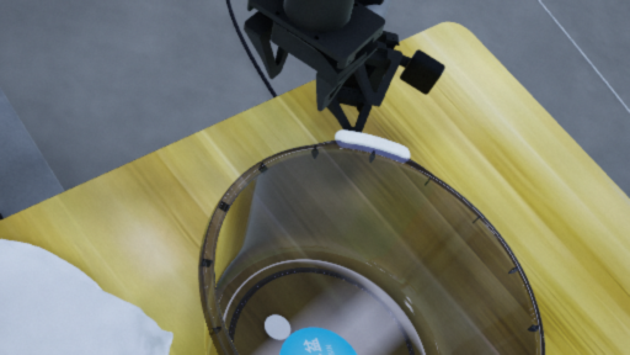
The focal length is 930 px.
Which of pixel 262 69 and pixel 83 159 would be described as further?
pixel 262 69

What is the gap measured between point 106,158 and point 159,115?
0.183 m

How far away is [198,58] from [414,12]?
2.400 ft

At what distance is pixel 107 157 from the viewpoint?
1992 mm

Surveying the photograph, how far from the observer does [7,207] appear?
1.618 meters

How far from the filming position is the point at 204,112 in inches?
85.30

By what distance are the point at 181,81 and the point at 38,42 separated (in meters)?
0.332

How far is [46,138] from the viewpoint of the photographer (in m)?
1.960

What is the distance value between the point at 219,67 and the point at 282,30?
1521 mm

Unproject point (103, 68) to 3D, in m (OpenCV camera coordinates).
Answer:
(-0.482, -0.249, 2.130)

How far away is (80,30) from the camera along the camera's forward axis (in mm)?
2170

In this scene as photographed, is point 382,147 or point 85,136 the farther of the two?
point 85,136

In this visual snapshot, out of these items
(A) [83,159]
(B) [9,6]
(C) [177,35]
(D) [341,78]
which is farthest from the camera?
(C) [177,35]

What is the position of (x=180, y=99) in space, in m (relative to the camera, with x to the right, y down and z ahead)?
(-0.313, -0.181, 2.162)

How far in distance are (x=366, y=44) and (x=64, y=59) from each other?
1441 mm

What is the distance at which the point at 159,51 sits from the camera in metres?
2.225

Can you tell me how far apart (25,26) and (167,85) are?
345 millimetres

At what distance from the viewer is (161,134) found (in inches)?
81.94

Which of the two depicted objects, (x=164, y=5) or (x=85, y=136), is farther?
(x=164, y=5)

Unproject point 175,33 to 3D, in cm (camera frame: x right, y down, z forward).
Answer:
(-34.1, -35.0, 227.7)

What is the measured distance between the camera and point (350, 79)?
116.1 centimetres

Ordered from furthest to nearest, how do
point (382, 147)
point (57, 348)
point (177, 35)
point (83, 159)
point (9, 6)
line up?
point (177, 35)
point (9, 6)
point (83, 159)
point (382, 147)
point (57, 348)

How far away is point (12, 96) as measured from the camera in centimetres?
199.0
